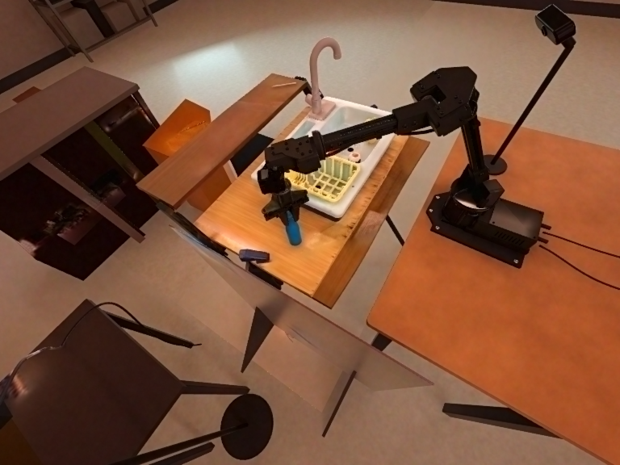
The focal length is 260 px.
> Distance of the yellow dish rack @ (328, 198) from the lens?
Maybe 58.8 centimetres.
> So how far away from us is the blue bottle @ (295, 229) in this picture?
The camera is 58.2 centimetres from the blue bottle @ (295, 229).
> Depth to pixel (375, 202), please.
About 69.8 centimetres from the camera.
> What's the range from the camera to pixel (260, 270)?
Looks like 66.5 centimetres.
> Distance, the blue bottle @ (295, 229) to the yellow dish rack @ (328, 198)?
My estimate is 10.2 centimetres.
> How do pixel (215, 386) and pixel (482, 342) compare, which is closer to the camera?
I'd say pixel (482, 342).
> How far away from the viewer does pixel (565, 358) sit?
About 48.3 centimetres.
